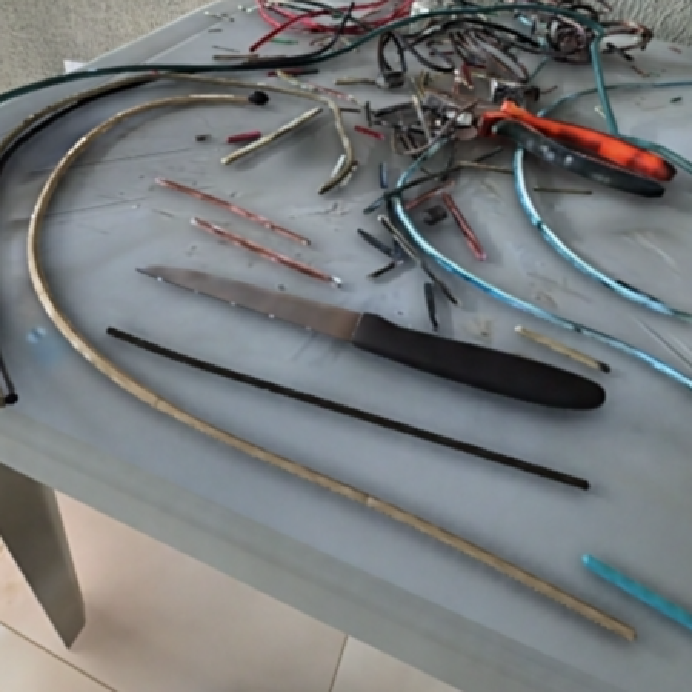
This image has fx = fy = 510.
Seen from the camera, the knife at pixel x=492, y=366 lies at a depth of 22.8 centimeters.
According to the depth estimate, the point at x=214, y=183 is 32.1 centimeters from the camera.
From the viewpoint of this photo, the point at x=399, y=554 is 19.4 centimeters away.
